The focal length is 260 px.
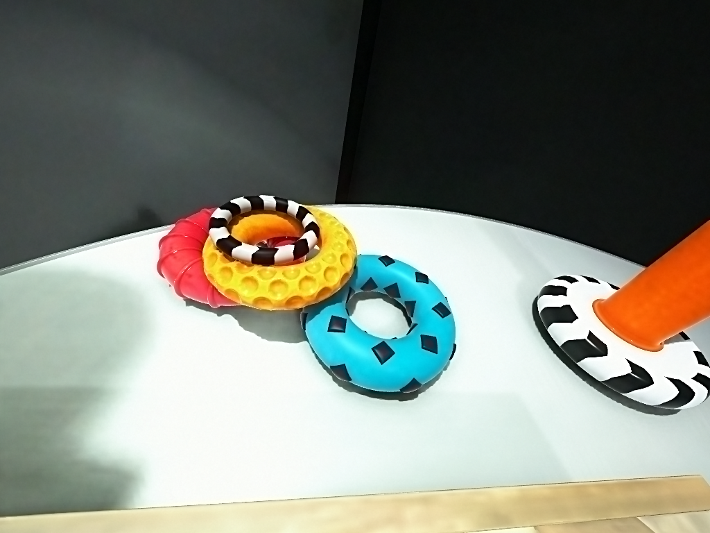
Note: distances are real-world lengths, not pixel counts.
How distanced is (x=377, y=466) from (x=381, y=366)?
1.72 inches

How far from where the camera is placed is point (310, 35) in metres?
1.06

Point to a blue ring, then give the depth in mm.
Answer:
[438, 330], 146 mm

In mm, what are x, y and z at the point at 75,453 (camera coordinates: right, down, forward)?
(-112, 75, 104)

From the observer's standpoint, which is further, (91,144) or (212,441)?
(91,144)

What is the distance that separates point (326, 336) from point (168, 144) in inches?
50.33

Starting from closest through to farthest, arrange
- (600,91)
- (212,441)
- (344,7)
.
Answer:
(212,441), (600,91), (344,7)

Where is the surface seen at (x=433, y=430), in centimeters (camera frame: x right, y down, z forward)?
(4.1, 8.5, 13.4)

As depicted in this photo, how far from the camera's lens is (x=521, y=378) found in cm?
16.6

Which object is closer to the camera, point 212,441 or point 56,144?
point 212,441

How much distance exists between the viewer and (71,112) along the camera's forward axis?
33.32 inches

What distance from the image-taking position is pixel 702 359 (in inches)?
6.66

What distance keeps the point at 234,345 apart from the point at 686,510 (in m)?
0.19

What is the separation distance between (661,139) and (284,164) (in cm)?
133.1

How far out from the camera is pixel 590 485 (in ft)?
0.26

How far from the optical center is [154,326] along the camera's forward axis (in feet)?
0.48

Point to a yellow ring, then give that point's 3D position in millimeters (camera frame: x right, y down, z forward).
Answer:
[329, 269], at (-13, 2, 137)

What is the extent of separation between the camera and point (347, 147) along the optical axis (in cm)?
147.5

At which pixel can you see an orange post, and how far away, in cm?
[616, 348], 16.4 cm

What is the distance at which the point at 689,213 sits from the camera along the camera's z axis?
1.862 ft
